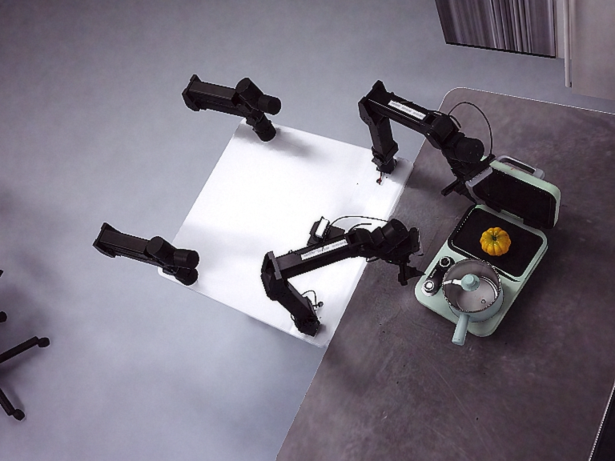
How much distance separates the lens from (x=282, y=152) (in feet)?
7.84

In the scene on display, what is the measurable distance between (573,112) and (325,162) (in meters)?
0.82

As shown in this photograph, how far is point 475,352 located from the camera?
1857mm

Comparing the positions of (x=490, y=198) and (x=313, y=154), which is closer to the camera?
(x=490, y=198)

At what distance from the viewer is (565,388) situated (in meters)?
1.74

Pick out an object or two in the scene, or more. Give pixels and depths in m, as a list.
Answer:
- yellow pumpkin (497, 239): 1.873 m
- clear lid (467, 275): 1.765 m
- small green pot (484, 315): 1.799 m

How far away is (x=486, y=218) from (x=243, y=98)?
888mm

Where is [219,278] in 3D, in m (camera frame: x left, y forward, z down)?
(0.303, 2.249, 0.166)

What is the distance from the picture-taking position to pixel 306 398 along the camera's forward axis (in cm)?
197.2

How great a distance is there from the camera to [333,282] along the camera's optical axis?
6.911 ft

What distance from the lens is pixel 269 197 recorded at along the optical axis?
232.4 cm

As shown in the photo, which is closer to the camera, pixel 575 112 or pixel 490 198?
pixel 490 198

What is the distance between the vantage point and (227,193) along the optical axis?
94.15 inches

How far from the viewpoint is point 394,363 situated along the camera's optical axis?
1.93m

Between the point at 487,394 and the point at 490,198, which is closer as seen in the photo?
the point at 487,394

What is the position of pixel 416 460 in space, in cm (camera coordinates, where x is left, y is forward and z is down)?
(-29.7, 178.6, 62.6)

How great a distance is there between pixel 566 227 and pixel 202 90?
4.228 ft

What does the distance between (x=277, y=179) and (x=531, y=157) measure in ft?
2.82
